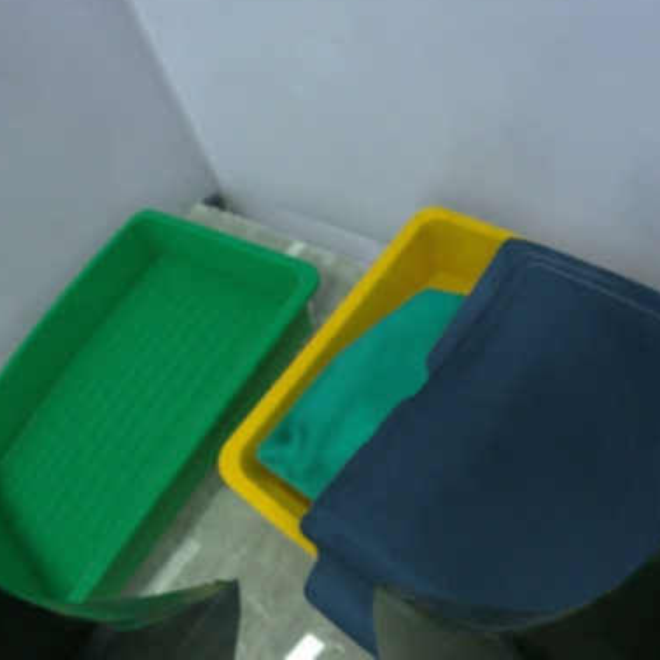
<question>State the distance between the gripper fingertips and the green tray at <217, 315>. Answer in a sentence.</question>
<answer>Measured at the fingertips, my distance to the green tray at <217, 315> is 32.1 cm.</answer>
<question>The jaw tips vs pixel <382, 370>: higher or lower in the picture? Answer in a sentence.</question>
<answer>In the picture, the jaw tips appear lower than pixel <382, 370>.</answer>
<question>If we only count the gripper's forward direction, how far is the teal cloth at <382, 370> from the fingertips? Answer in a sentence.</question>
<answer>Looking down the gripper's axis, the fingertips are behind the teal cloth by 16.2 cm.</answer>
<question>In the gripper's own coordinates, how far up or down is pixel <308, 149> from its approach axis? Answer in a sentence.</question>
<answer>Seen from the wrist camera, pixel <308, 149> sits off the gripper axis vertically, at 15.2 cm up.</answer>
